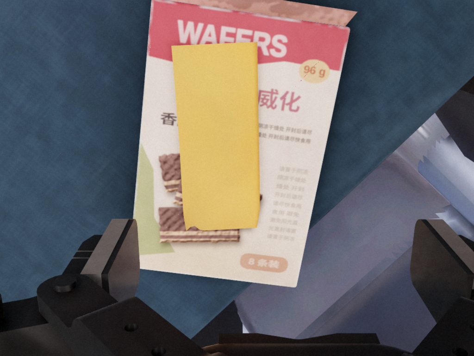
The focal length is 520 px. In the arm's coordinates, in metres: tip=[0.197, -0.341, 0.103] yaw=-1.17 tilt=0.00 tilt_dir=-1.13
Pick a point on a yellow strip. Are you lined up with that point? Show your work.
Yellow strip: pixel (218, 89)
Going straight down, the gripper lands at: (258, 143)
Gap right in the picture ~ -0.022 m
Gap up in the picture ~ 0.029 m
Picture right, in the arm's axes = (cos(yaw), sin(yaw)) = (cos(-1.17), sin(-1.17)) = (0.390, -0.921)
Picture up, in the arm's axes = (-sin(yaw), cos(yaw)) = (0.921, 0.390)
Move = gap right * picture right + gap up * picture up = -0.022 * (0.390, -0.921) + 0.029 * (0.921, 0.390) = (0.018, 0.032) m
Target = tip + move = (0.197, -0.341) + (0.018, 0.032) = (0.215, -0.309) m
Length of the move = sqrt(0.018**2 + 0.032**2) = 0.037 m
Lined up (within 0.02 m)? 0.037 >= 0.02, so no
